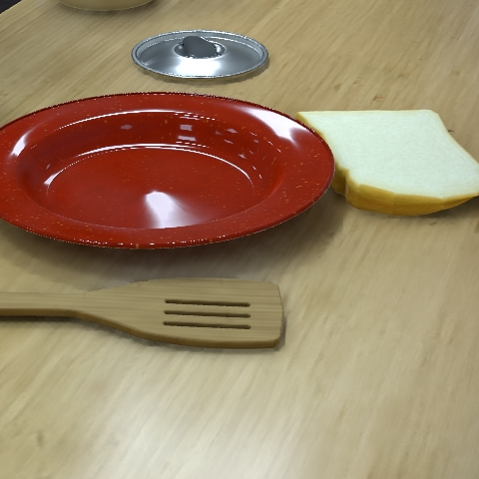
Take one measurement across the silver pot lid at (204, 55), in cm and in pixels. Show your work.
Real span ≈ 12.1 cm
Edge pixels: (131, 55), (268, 55)
Span in pixels = 268 - 131 = 137 px
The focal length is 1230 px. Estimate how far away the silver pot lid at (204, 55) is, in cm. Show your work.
Distance from the camera = focal length · real span / span in pixels = 1230 · 12.1 / 137 = 108.6 cm
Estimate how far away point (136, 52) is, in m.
1.104
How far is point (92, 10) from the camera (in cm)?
122.7
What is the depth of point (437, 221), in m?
0.834
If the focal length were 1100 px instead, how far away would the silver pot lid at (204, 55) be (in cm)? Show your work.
Distance from the camera = focal length · real span / span in pixels = 1100 · 12.1 / 137 = 97.2 cm
